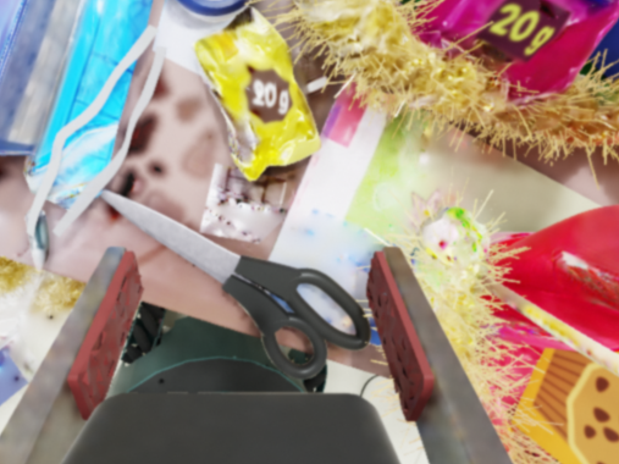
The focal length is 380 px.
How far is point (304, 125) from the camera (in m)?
0.209
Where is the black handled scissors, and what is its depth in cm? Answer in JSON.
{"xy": [199, 252], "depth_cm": 21.9}
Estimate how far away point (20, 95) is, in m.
0.161
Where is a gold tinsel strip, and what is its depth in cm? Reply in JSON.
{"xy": [447, 285], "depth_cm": 17.3}
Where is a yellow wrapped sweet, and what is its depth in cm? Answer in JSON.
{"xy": [263, 121], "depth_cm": 19.8}
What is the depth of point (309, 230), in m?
0.234
